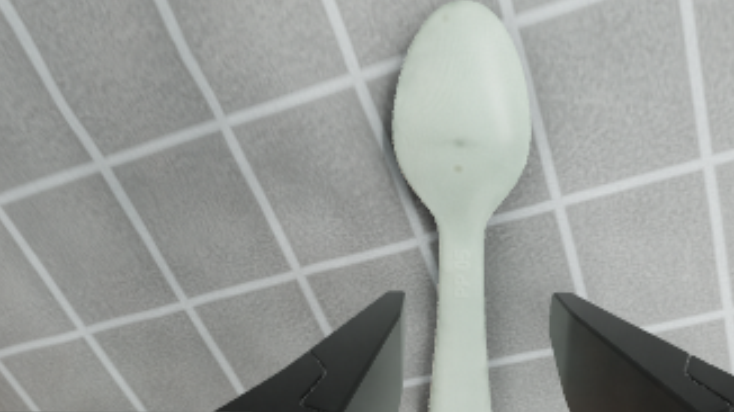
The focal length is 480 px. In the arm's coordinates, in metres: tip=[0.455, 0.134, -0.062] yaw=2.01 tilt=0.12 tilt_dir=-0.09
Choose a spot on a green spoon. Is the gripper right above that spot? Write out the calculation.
Green spoon: at (451, 70)
Where the gripper would land: (475, 258)
Offset right in the picture ≈ -0.008 m
Offset up in the picture ≈ 0.050 m
Picture right, in the arm's axes = (cos(yaw), sin(yaw)) = (cos(2.01), sin(2.01)) = (-0.425, 0.905)
Picture up, in the arm's axes = (-sin(yaw), cos(yaw)) = (-0.905, -0.425)
Move = offset right · picture right + offset up · picture up = -0.008 · (-0.425, 0.905) + 0.050 · (-0.905, -0.425) = (-0.042, -0.028) m
New position = tip + move = (0.455, 0.134) + (-0.042, -0.028) = (0.413, 0.106) m
Length of the move = √((-0.042)² + (-0.028)²) = 0.050 m
Lined up (within 0.02 m)? 0.050 ≥ 0.02, so no
